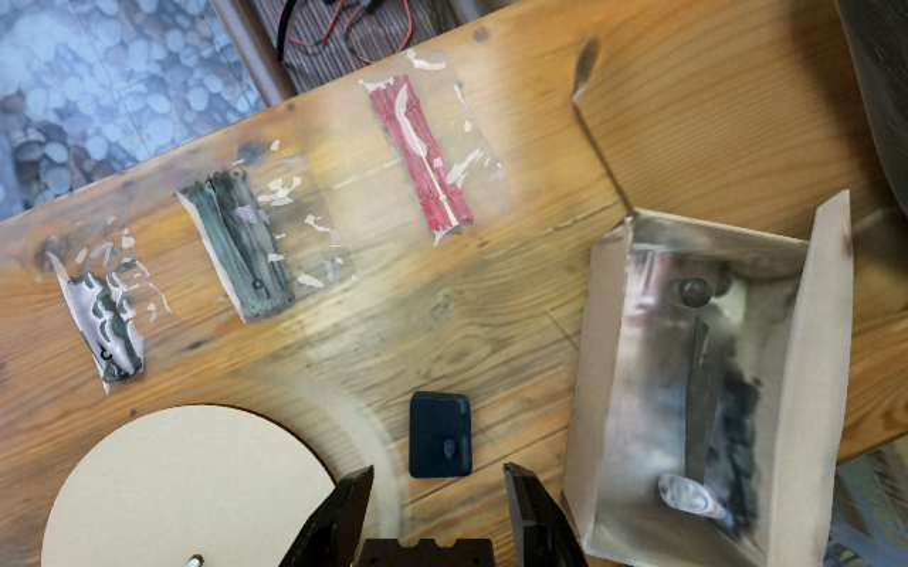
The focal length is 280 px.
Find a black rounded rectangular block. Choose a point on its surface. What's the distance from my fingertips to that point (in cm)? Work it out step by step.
Where the fingertips would meet: at (440, 468), depth ≈ 15.2 cm
Black rounded rectangular block: at (443, 428), depth ≈ 20.0 cm
Forward = object depth - fingertip depth = 20.0 - 15.2 = 4.8 cm
Right of the fingertips ≈ 0.0 cm
Down from the fingertips ≈ 0.3 cm
Total distance = sqrt(forward^2 + right^2 + down^2) = sqrt(4.8^2 + 0.0^2 + 0.3^2) = 4.8 cm
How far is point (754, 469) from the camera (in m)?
0.175
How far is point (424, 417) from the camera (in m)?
0.199
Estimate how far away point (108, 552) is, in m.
0.187
